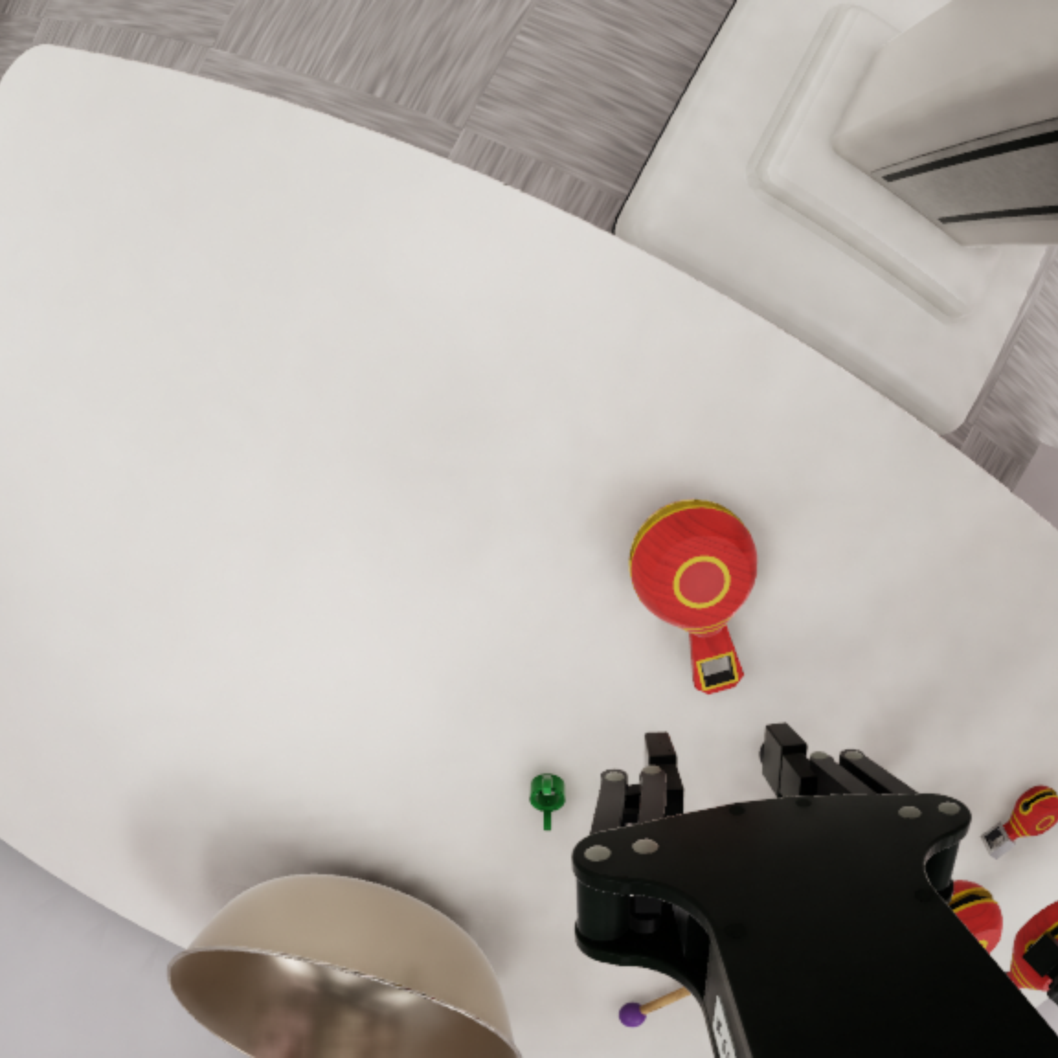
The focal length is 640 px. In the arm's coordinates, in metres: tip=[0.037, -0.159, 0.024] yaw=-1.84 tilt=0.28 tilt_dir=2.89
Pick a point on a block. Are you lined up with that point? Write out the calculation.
Block: pixel (695, 588)
Going straight down, the gripper lands at: (672, 611)
Offset right in the picture: about 0.001 m
Offset up in the picture: about 0.028 m
Picture right, in the arm's axes = (cos(yaw), sin(yaw)) = (cos(-1.84), sin(-1.84)) = (-0.266, -0.964)
Picture up, in the arm's axes = (-sin(yaw), cos(yaw)) = (0.964, -0.266)
Move = offset right * picture right + offset up * picture up = 0.001 * (-0.266, -0.964) + 0.028 * (0.964, -0.266) = (0.027, -0.008) m
New position = tip + move = (0.037, -0.159) + (0.027, -0.008) = (0.064, -0.167) m
Length of the move = sqrt(0.027^2 + (-0.008)^2) = 0.028 m
Lined up (within 0.02 m)? 0.028 >= 0.02, so no
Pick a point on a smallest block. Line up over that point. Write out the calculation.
Smallest block: pixel (1025, 812)
Going straight down, the gripper lands at: (672, 611)
Offset right in the picture: about 0.251 m
Offset up in the picture: about -0.163 m
Picture right, in the arm's axes = (cos(yaw), sin(yaw)) = (cos(-1.84), sin(-1.84)) = (-0.266, -0.964)
Picture up, in the arm's axes = (-sin(yaw), cos(yaw)) = (0.964, -0.266)
Move = offset right * picture right + offset up * picture up = 0.251 * (-0.266, -0.964) + (-0.163) * (0.964, -0.266) = (-0.224, -0.199) m
New position = tip + move = (0.037, -0.159) + (-0.224, -0.199) = (-0.187, -0.358) m
Length of the move = sqrt((-0.224)^2 + (-0.199)^2) = 0.300 m
Lined up to begin with (within 0.02 m)? 0.300 >= 0.02, so no
